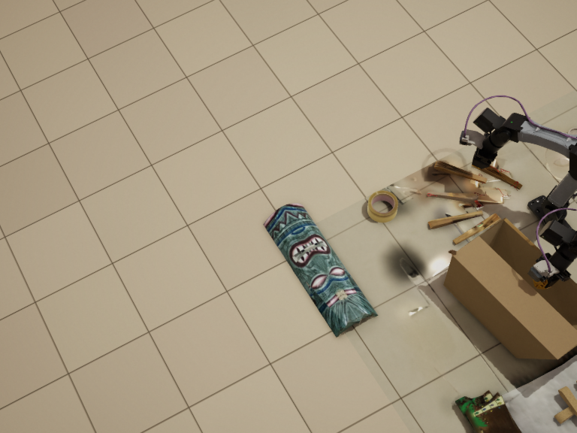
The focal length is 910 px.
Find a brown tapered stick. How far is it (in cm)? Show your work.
Location: (442, 165)
Edges: (435, 164), (486, 181)
Span in pixels = √((486 − 435)² + (181 − 164)²) = 54 px
Actual span ≈ 18.7 cm
Depth = focal length × actual span / span in pixels = 910 × 18.7 / 54 = 315.1 cm
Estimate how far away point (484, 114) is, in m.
2.936
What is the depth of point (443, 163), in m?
3.269
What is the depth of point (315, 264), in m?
3.090
